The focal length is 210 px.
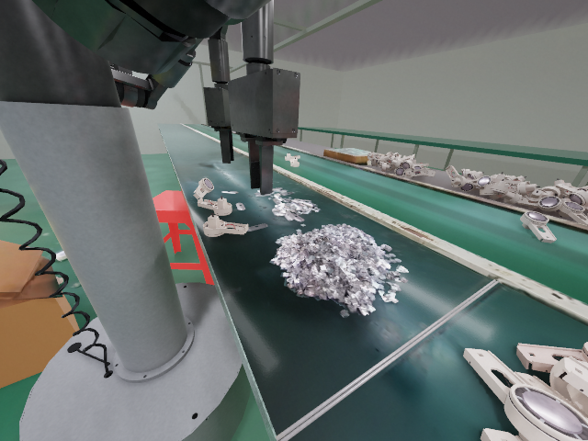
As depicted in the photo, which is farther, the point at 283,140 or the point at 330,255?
the point at 283,140

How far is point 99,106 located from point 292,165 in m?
0.808

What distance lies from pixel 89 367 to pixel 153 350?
7.79 inches

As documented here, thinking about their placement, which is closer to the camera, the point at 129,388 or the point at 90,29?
the point at 90,29

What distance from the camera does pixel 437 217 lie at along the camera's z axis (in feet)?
1.881

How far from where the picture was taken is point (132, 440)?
1.397 ft

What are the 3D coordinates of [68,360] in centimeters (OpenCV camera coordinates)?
(-59.2, 36.8, 55.5)

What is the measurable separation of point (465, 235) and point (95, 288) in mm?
784

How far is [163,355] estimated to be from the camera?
534 mm

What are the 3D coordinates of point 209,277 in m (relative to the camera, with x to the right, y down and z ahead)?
(-0.438, 0.291, 1.089)

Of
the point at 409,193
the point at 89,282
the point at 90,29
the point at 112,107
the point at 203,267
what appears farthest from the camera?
the point at 203,267

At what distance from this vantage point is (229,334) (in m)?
0.639

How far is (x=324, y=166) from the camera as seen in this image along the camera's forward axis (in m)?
1.113

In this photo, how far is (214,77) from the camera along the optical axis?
53.6 cm

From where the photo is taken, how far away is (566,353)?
0.220m

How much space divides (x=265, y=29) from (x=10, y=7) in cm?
29.0

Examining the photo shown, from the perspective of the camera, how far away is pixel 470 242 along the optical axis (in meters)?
0.459
